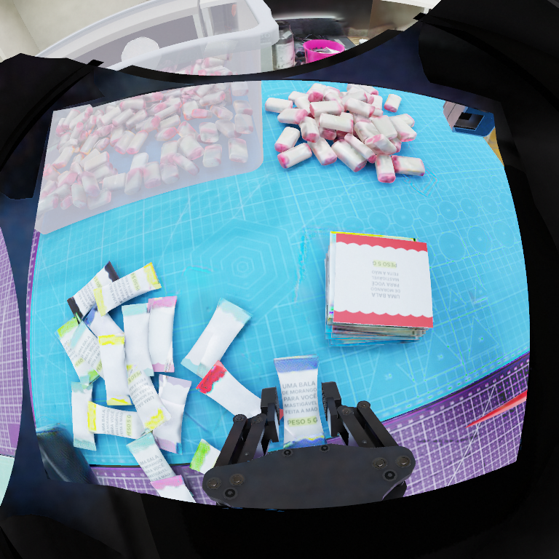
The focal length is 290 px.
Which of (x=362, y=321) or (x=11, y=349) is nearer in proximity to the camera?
(x=362, y=321)

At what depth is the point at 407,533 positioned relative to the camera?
1.3 cm

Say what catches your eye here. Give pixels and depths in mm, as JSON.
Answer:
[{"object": "wrapped sweet", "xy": [121, 397], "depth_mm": 190}]

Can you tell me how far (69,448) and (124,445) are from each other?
57 mm

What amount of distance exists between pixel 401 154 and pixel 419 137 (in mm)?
48

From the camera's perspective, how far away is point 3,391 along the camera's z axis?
19.7 centimetres

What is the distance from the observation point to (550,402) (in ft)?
0.044

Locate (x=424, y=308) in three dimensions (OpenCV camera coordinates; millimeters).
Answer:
(99, 20, 176)

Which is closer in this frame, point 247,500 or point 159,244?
point 247,500

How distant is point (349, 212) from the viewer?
0.819 feet

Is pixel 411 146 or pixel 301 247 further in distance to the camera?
pixel 411 146

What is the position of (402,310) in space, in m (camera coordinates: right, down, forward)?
(0.082, 0.021, 0.177)

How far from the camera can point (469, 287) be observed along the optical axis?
8.65 inches

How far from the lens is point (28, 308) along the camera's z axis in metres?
0.230

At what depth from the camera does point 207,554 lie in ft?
0.043

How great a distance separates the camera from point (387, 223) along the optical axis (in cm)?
24.4

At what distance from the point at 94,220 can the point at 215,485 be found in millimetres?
285

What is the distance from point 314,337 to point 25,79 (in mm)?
215
